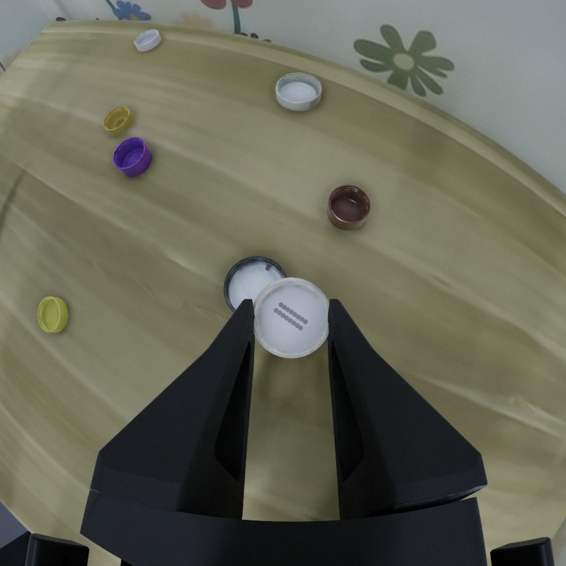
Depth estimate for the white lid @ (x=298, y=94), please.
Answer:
about 240 mm
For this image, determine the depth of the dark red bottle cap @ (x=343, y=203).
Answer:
about 223 mm
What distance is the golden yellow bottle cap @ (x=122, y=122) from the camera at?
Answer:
about 245 mm
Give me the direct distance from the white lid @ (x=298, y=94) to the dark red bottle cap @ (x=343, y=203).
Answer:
about 113 mm
